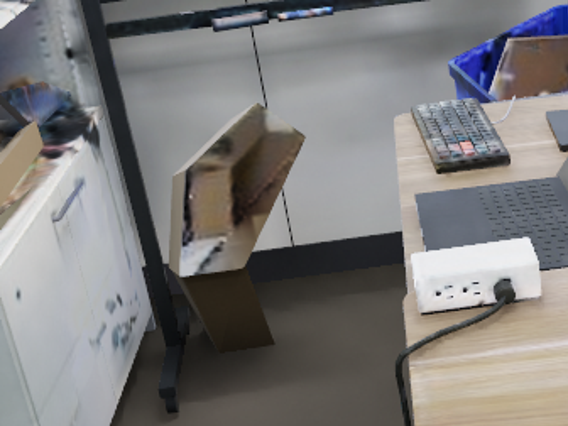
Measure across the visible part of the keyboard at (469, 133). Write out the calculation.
Actual size ≈ 12.0 cm
Opposite edges: (422, 140), (496, 130)
Size in pixels = √((496 − 422)² + (140 − 130)²) = 75 px
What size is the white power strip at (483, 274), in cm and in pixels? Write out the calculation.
Actual size ≈ 13.9 cm
Opposite edges: (414, 284), (539, 267)
Size in pixels = √((539 − 414)² + (284 − 267)²) = 126 px
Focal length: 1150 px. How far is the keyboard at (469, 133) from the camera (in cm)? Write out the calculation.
Distance = focal length × actual size ÷ size in pixels = 1150 × 12.0 ÷ 75 = 184.0 cm
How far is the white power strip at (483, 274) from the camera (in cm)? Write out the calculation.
Distance = focal length × actual size ÷ size in pixels = 1150 × 13.9 ÷ 126 = 126.9 cm
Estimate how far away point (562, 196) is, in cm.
159.6
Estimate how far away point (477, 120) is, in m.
1.91
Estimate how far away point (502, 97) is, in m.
2.42
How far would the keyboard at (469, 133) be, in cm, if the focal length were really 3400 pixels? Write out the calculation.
Distance = focal length × actual size ÷ size in pixels = 3400 × 12.0 ÷ 75 = 544.0 cm
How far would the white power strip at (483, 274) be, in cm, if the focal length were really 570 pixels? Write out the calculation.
Distance = focal length × actual size ÷ size in pixels = 570 × 13.9 ÷ 126 = 62.9 cm
